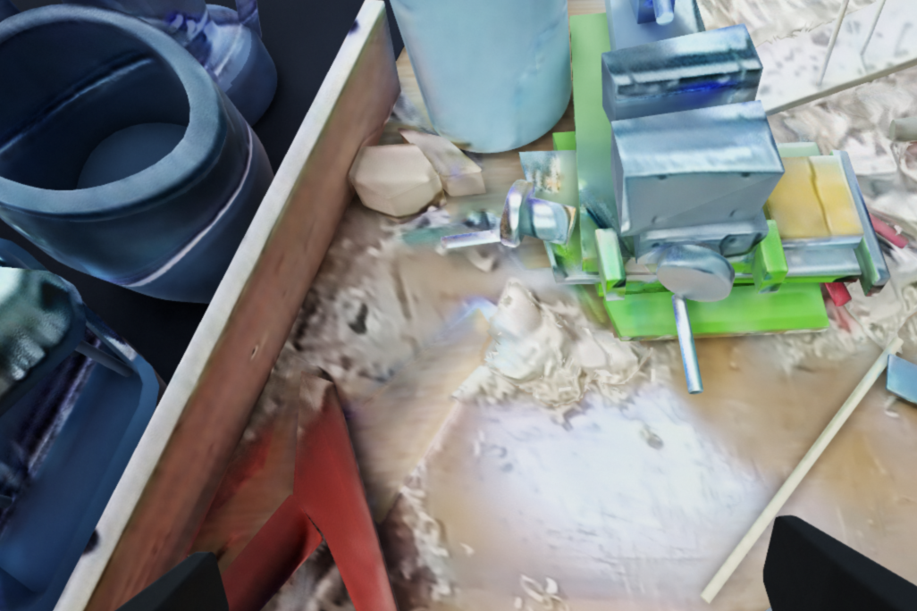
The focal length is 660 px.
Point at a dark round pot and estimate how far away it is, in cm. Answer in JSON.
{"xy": [75, 107], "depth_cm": 44.5}
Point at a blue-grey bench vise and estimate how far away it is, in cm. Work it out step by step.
Pixel: (723, 250)
Edges: (573, 88), (890, 274)
Span in pixels = √((890 − 573)² + (274 − 88)²) = 368 px
Actual span ≈ 22.6 cm
Distance = focal length × actual span ÷ span in pixels = 660 × 22.6 ÷ 368 = 40.5 cm
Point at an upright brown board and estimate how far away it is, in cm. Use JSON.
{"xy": [191, 403], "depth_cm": 32.4}
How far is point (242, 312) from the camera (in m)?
0.35
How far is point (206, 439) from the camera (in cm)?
36.1
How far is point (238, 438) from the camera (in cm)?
42.0
